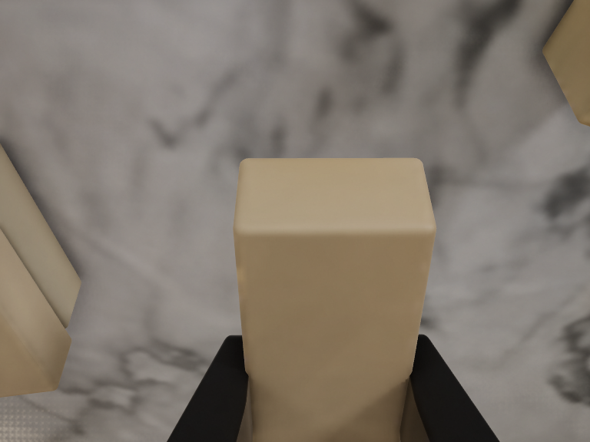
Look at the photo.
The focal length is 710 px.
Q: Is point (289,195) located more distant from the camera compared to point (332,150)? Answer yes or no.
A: no
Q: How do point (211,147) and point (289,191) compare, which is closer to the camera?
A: point (289,191)
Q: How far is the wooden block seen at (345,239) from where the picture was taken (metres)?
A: about 0.087 m
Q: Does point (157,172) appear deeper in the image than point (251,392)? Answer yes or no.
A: yes
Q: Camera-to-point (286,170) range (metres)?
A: about 0.094 m
